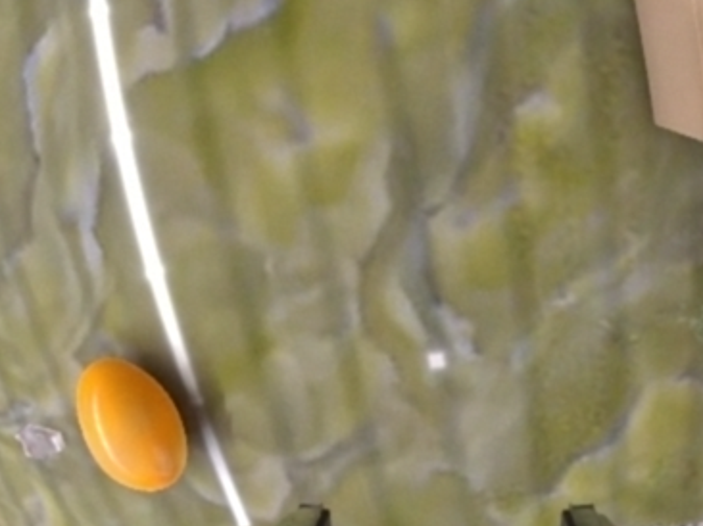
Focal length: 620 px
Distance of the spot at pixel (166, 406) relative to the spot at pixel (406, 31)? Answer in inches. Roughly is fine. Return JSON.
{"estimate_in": 8}
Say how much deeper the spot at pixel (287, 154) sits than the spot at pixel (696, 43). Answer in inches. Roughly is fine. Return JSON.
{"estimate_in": 4}
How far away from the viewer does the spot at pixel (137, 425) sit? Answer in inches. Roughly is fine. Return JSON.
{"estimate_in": 10}
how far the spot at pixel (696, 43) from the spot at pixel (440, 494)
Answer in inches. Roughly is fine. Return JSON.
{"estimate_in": 9}
